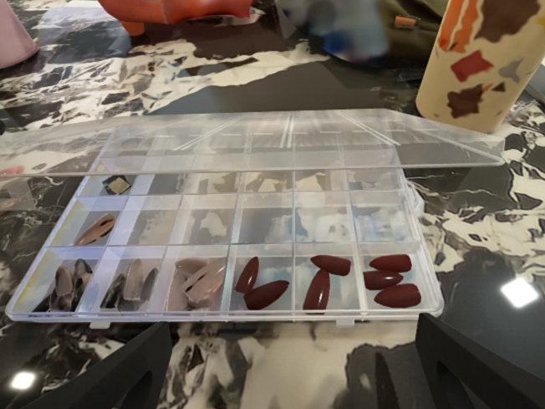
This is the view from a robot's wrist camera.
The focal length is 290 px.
The false nail seen at <117, 295> has a depth from the camera of 15 cm.
Ranking the surface at <428, 378> and the clear compartment box seen at <288, 199> by depth, the farther comes out as the clear compartment box seen at <288, 199>.
Measured from the camera, the surface at <473, 44> is 15 cm away.
The picture puts the surface at <511, 82> at a depth of 16 cm.
In this image, the depth of the surface at <182, 309> is roughly 15 cm.
Between the surface at <53, 231> and the surface at <341, 317>, the one lying at greater depth is the surface at <53, 231>.
Straight-line distance, the false nail seen at <117, 295> to the clear compartment box seen at <288, 199>: 10 cm.
The surface at <456, 21> lies at roughly 16 cm from the camera.
